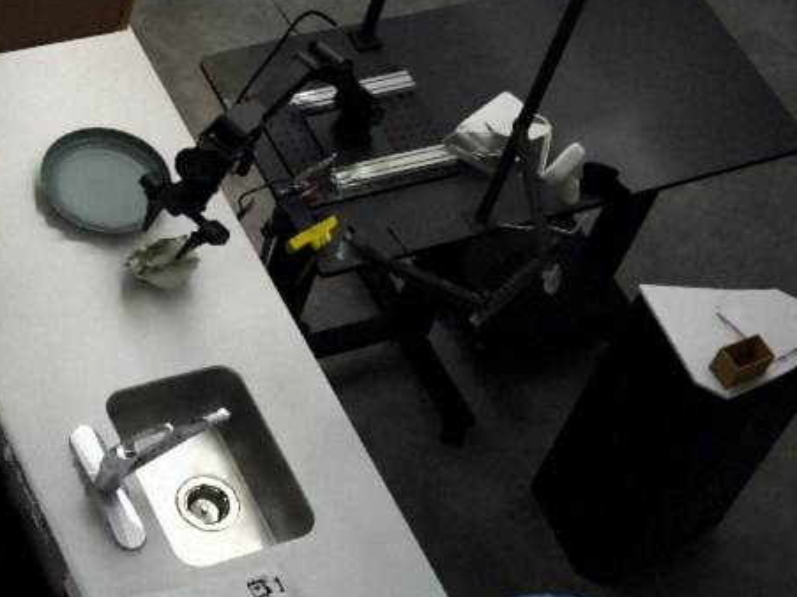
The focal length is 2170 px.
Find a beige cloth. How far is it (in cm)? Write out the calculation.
Location: (156, 265)
Edge pixels: (149, 243), (185, 279)
Apparent size = √((185 - 149)² + (279 - 243)²) = 51 px
True size ≈ 9.5 cm
Distance from the camera = focal length × true size / apparent size = 2170 × 9.5 / 51 = 404.2 cm
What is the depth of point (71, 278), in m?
3.946
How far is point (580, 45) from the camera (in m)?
4.639
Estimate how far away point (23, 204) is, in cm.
402.7
